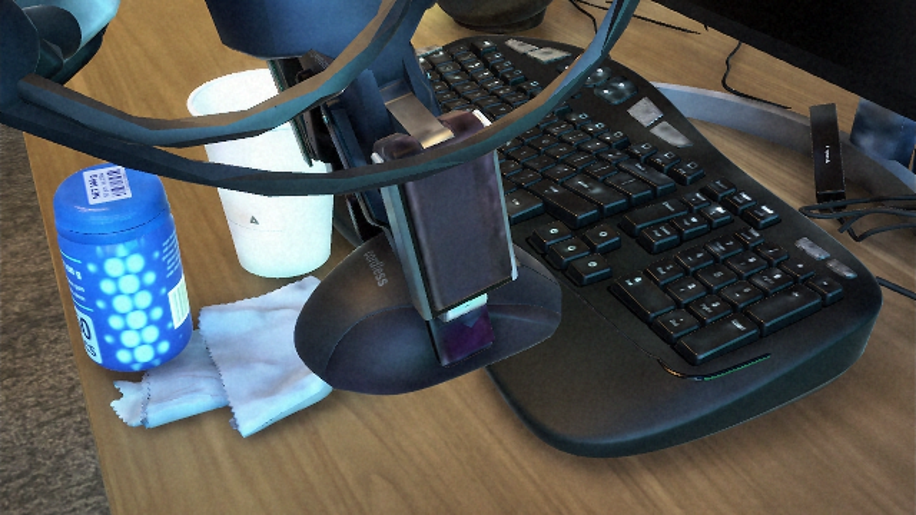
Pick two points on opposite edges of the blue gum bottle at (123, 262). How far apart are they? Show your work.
True size ≈ 10.9 cm
Opposite edges: (99, 164), (150, 368)
Size in pixels = √((150 - 99)² + (368 - 164)²) = 210 px
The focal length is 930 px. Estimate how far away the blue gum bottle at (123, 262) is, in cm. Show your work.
Depth = focal length × true size / size in pixels = 930 × 10.9 / 210 = 48.3 cm
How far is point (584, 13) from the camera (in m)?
1.029
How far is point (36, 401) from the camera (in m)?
1.595
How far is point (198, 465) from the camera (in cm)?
43.5
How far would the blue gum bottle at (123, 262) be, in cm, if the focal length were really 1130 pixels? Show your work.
Depth = focal length × true size / size in pixels = 1130 × 10.9 / 210 = 58.7 cm
